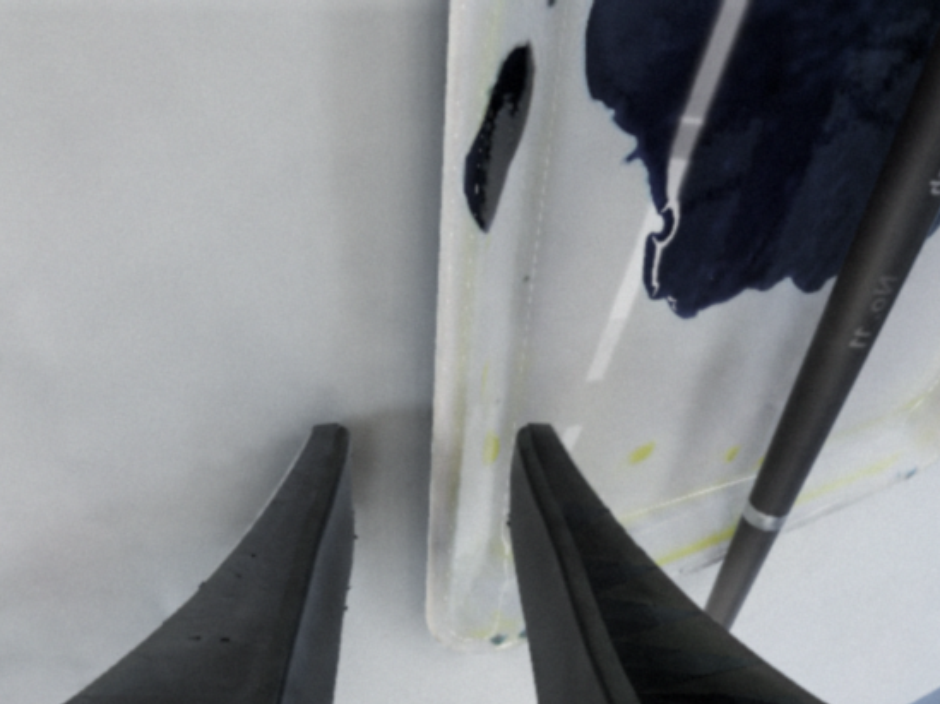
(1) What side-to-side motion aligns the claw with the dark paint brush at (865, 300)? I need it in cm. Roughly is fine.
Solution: Something like 8 centimetres to the right.
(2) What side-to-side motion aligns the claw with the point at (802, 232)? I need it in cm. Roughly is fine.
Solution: Something like 7 centimetres to the right.
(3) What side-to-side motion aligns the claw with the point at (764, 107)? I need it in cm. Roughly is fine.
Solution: Something like 6 centimetres to the right.
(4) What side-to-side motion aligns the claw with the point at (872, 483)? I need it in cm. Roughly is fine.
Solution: Something like 13 centimetres to the right.
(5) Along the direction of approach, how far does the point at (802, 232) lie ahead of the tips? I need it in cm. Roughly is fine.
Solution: 4 centimetres.
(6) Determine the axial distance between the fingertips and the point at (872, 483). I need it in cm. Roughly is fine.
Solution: 6 centimetres ahead.
